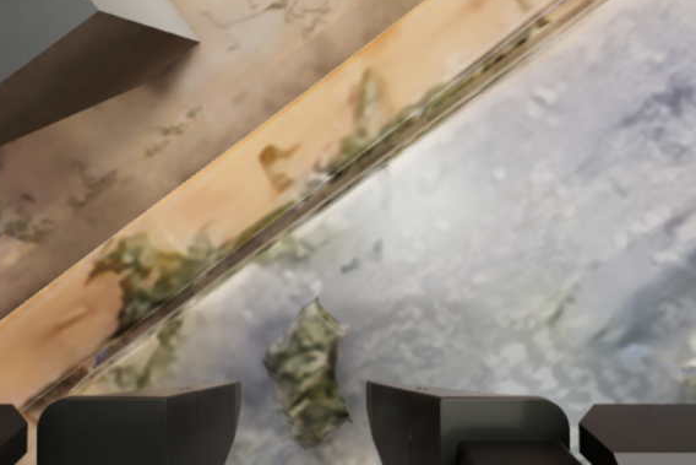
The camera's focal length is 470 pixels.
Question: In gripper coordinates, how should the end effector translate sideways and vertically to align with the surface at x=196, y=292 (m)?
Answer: The gripper should go 0.049 m to the left and 0.026 m up.

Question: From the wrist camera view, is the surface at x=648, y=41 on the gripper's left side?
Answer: Nope

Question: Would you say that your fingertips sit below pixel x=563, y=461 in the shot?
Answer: Nope.

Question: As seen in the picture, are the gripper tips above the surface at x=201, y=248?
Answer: Nope.

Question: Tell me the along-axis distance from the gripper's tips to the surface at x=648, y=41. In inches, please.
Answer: 0.6 in ahead.

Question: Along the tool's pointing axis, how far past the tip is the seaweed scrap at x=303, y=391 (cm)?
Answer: Around 1.2 cm to go.

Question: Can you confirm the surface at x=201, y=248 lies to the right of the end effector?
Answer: Nope

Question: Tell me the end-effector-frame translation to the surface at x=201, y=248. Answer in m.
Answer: Measured from the fingertips in the gripper's frame, the surface at x=201, y=248 lies 0.046 m to the left, 0.047 m up and 0.037 m forward.

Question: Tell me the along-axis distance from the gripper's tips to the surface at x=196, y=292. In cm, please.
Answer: Around 4.2 cm forward.

